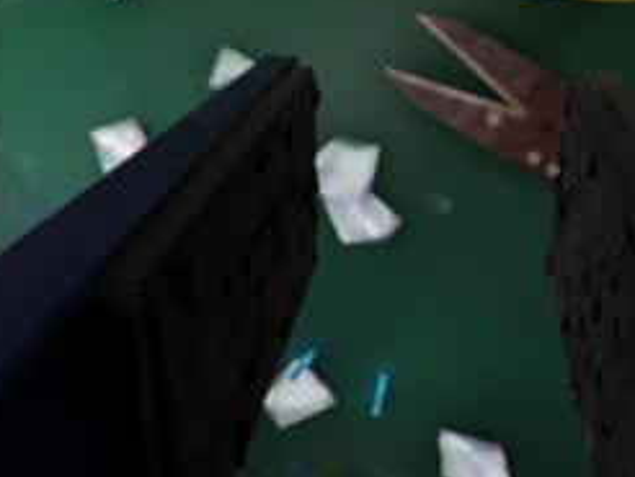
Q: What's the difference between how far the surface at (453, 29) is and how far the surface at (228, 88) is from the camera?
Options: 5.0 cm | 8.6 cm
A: 8.6 cm
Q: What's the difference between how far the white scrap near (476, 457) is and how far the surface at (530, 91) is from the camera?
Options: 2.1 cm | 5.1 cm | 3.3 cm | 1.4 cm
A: 3.3 cm
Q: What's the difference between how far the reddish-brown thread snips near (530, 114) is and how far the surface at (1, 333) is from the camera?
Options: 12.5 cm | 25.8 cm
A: 12.5 cm
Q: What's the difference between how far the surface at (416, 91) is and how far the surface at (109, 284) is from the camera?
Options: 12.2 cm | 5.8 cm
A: 12.2 cm
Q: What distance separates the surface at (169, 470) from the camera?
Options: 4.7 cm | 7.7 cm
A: 4.7 cm
